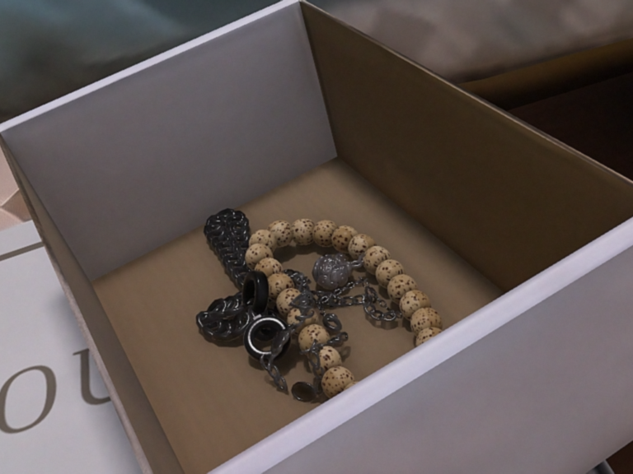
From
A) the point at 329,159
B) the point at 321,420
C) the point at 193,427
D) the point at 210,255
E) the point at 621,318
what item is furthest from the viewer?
the point at 329,159

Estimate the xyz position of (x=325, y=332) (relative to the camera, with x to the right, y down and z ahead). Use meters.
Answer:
(0.003, 0.029, 0.242)

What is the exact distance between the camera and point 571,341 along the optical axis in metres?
0.17

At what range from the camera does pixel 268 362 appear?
250 mm

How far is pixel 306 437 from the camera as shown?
141 mm

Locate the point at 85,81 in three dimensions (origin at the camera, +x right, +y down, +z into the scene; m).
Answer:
(-0.128, -0.086, 0.439)

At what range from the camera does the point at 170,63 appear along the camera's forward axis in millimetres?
282

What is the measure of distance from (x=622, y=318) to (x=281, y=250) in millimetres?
149

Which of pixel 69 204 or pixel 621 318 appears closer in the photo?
pixel 621 318

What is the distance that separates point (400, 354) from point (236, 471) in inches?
4.38

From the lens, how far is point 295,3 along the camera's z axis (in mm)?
293

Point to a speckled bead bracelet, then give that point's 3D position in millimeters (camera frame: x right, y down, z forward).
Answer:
(269, 239), at (-17, 1, 279)

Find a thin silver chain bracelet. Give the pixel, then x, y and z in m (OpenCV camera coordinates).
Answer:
(277,349), at (-0.012, 0.034, 0.241)

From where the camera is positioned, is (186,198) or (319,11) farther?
(186,198)

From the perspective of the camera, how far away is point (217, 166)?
12.21 inches

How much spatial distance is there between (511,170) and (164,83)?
0.440 feet

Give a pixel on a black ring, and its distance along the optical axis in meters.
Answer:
(256, 285), 0.257 meters

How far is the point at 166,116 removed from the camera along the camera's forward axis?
0.29 meters

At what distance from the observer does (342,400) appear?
0.14 metres

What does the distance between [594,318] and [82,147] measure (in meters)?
0.19

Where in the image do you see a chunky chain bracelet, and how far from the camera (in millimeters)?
[229,241], 300 millimeters
